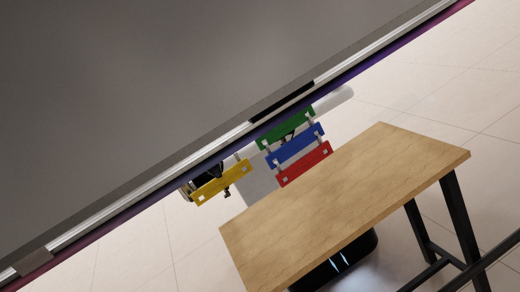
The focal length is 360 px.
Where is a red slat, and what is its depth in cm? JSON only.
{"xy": [318, 155], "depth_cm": 89.7}
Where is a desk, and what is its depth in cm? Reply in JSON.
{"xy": [397, 164], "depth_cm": 98.1}
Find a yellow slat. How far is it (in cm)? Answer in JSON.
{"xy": [235, 174], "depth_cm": 87.4}
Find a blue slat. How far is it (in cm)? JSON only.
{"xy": [289, 152], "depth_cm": 86.7}
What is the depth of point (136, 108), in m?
0.64
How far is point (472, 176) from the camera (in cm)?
169.1
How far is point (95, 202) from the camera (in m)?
0.66
